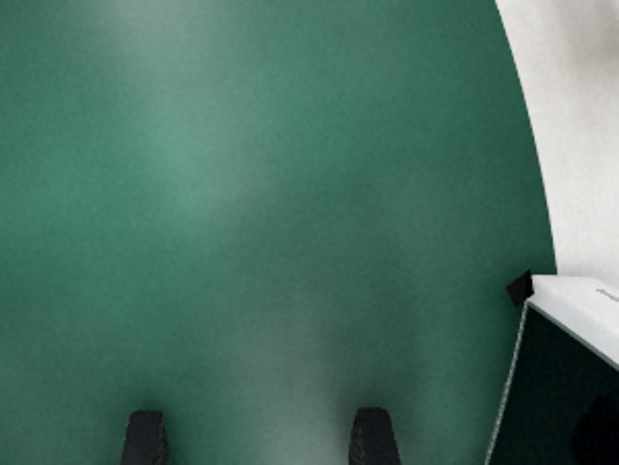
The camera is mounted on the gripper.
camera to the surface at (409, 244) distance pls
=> 0.115 m
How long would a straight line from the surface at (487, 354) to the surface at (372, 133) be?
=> 0.062 m
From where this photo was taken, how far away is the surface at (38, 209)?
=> 0.102 m
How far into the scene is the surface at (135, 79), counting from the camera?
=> 0.100 m
